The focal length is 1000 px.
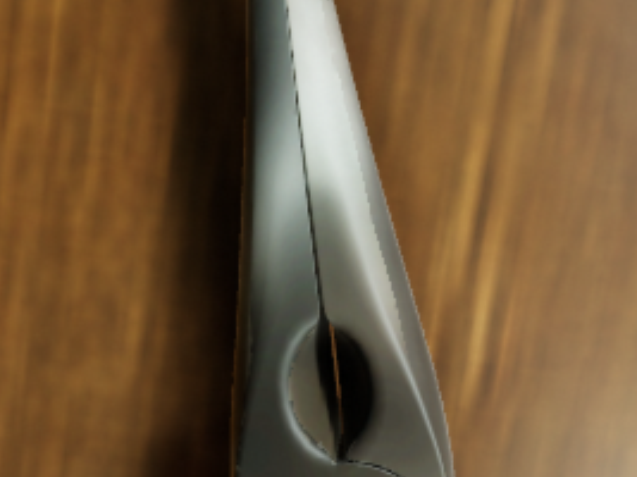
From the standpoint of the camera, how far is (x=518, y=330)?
9.9 cm

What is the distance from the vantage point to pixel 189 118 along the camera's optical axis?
0.094 m

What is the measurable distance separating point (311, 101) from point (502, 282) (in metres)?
0.030

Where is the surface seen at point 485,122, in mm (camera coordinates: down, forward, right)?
(-11, 95, 16)

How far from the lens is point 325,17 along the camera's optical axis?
0.081m

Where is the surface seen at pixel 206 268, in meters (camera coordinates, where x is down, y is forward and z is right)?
(0.003, 0.097, -0.011)

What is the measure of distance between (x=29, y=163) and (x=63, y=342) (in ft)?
0.057

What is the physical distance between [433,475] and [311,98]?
3.2 cm

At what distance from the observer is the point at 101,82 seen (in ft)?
0.307

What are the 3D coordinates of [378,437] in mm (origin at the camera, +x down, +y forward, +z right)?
(16, 81, 5)

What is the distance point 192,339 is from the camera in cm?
9.8

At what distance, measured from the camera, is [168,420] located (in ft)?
0.326

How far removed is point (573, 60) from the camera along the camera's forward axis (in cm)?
9.4

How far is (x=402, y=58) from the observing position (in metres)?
0.094

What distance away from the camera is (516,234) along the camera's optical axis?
3.81 inches
